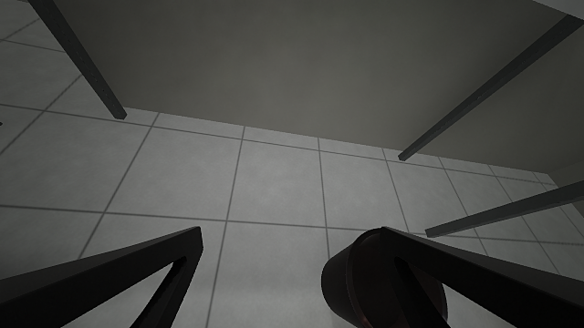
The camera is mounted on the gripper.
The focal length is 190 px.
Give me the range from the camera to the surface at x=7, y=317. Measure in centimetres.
3.2 cm
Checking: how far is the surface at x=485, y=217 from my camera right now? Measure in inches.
26.4 in
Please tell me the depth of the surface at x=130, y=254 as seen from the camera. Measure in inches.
2.2 in
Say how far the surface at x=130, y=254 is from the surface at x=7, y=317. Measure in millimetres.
23 mm
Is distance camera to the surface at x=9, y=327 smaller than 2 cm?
No
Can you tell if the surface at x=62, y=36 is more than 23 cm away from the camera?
Yes
